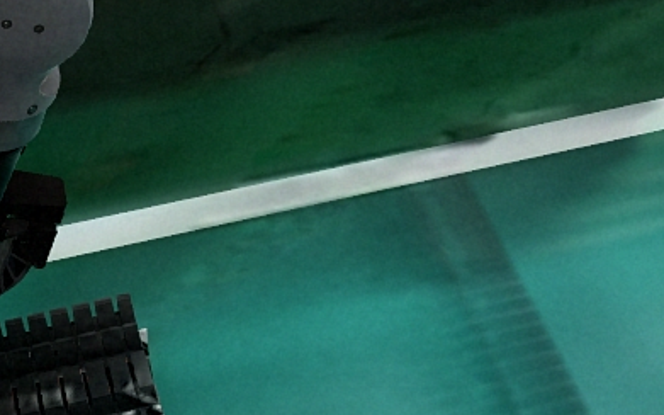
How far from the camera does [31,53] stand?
2.253 feet

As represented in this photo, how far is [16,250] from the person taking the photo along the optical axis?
848 millimetres

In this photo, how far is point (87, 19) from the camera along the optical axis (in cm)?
68.7

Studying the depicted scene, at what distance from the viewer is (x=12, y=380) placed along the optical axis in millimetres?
915

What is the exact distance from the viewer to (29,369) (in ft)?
3.013

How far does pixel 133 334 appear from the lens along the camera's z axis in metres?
0.928

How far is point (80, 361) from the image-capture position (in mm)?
925
